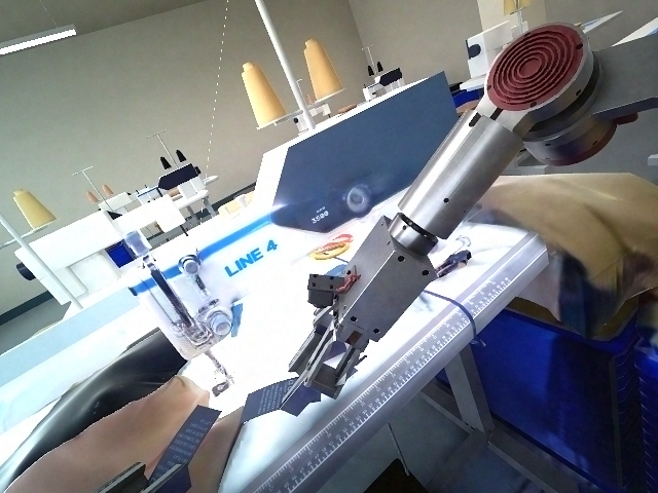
Distance from the dark thread snips at column 453, row 263 to the spot at pixel column 90, row 236?
Answer: Somewhere around 1343 millimeters.
How far is the spot at pixel column 106, row 467 from where the picture was taken?
Answer: That's 371 millimeters.
Estimate the distance between the camera and the dark thread snips at column 453, row 263.
Answer: Somewhere near 515 millimeters.
Where along the depth axis is the spot at pixel column 55, row 261, counting from the camera?
Answer: About 1221 millimeters from the camera.
